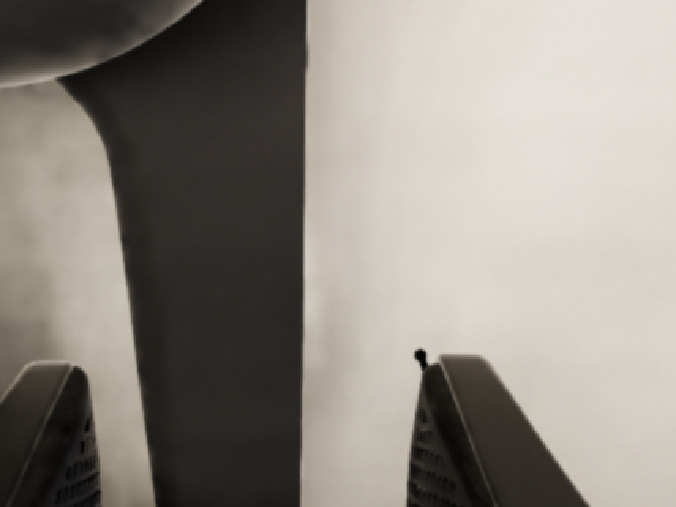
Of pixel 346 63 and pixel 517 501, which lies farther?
pixel 346 63

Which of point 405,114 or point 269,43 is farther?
point 405,114

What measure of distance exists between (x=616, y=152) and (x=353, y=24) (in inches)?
1.41

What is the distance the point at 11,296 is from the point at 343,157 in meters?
0.05

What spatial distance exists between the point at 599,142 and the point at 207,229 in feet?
0.20

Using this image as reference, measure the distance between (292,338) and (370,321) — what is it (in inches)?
2.03

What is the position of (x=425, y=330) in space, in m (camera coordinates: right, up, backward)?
(0.012, -0.010, -0.120)

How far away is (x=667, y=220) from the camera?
0.11 meters

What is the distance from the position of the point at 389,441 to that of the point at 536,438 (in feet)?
0.21

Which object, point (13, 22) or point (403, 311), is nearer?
point (13, 22)

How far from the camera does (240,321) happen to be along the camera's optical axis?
0.07 meters

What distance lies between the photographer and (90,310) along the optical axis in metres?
0.11

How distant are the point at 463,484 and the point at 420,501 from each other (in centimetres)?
1.5

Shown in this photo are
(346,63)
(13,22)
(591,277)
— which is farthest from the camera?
(591,277)

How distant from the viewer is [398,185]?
10.5 centimetres

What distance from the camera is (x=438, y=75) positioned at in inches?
3.80

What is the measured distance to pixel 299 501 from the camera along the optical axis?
7.9cm

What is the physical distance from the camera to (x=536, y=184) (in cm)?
10.7

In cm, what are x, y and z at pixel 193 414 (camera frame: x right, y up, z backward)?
(-1.2, -1.3, -7.1)

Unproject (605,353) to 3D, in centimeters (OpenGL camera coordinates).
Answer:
(3.7, -1.4, -12.5)

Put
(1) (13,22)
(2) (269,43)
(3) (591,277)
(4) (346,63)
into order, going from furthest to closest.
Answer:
1. (3) (591,277)
2. (4) (346,63)
3. (2) (269,43)
4. (1) (13,22)

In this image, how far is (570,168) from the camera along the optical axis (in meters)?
0.11

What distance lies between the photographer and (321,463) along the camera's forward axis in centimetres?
13.5
